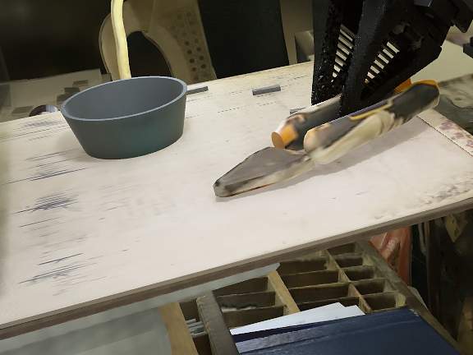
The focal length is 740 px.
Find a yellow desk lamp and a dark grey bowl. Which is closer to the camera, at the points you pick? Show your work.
Yellow desk lamp: pixel (117, 32), depth ≈ 83.1 cm
Dark grey bowl: pixel (147, 116), depth ≈ 50.0 cm
Comparison: 50.0 < 83.1
Answer: dark grey bowl
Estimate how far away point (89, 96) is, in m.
0.56
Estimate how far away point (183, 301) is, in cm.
71.2
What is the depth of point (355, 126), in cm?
46.6
